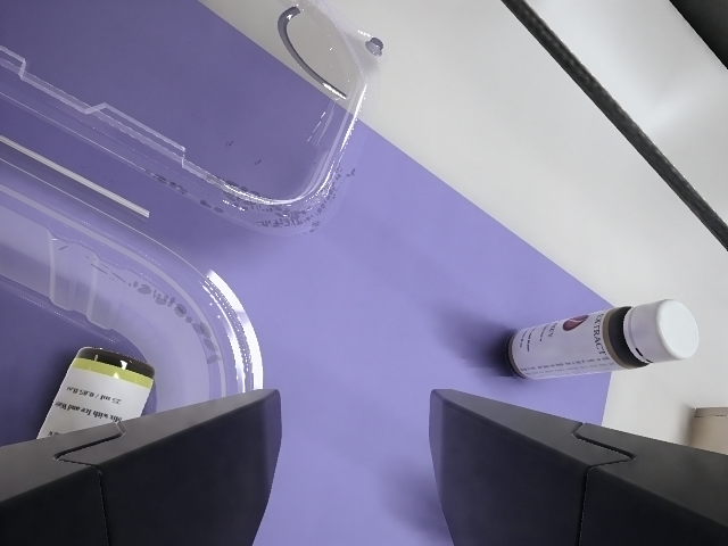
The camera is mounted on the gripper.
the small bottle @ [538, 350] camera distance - 0.212 m.
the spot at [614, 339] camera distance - 0.179 m.
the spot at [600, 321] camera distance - 0.187 m.
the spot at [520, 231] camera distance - 0.264 m.
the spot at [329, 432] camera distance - 0.189 m.
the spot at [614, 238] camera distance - 0.295 m.
